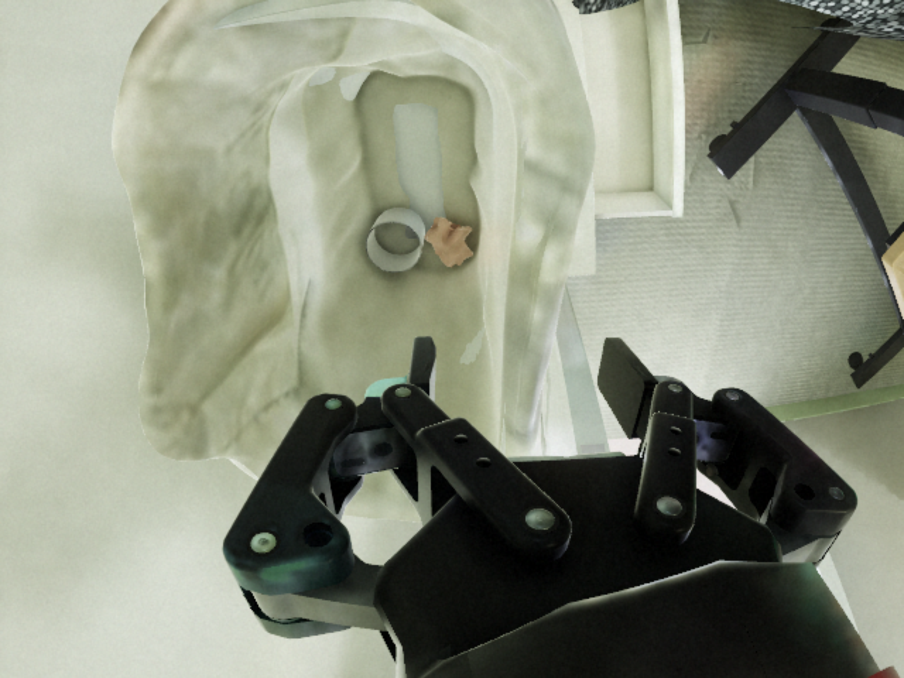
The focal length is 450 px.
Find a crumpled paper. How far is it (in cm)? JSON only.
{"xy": [438, 235], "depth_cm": 40.7}
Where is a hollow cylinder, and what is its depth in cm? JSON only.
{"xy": [407, 216], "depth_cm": 41.6}
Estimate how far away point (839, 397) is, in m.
1.322
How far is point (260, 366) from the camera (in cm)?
25.0
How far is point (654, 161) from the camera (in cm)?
46.9
